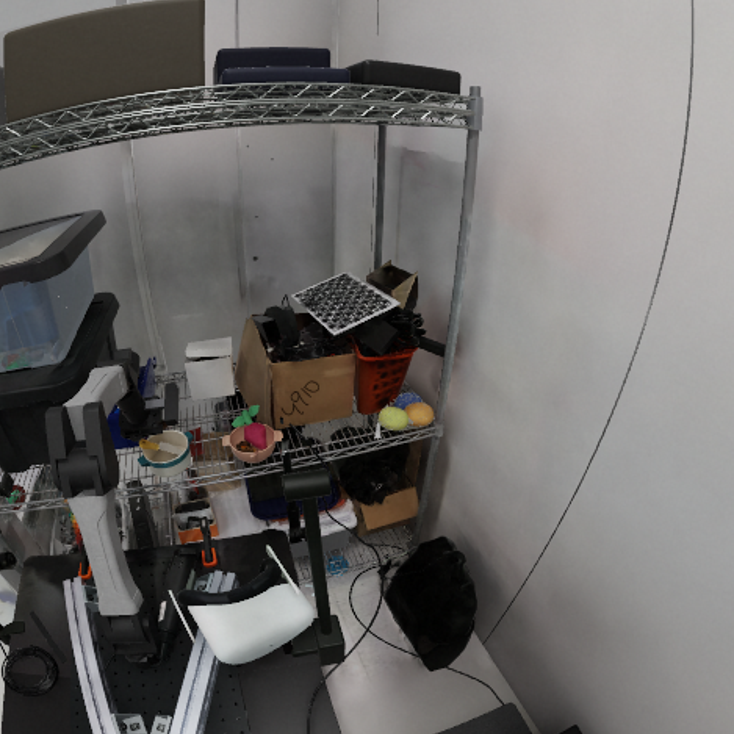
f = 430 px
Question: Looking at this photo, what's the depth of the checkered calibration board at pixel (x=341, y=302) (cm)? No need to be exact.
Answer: About 116 centimeters

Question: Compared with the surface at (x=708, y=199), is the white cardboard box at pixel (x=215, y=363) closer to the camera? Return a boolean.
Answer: False

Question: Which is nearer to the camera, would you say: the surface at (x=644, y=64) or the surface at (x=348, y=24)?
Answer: The surface at (x=644, y=64)

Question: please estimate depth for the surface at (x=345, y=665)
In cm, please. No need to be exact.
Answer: About 121 centimeters

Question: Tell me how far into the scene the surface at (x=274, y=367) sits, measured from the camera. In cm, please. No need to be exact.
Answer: About 106 centimeters

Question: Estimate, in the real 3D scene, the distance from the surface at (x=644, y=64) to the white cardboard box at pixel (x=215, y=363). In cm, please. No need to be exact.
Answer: About 126 centimeters

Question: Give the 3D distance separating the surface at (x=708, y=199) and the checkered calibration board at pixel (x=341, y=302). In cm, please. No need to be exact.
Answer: About 91 centimeters

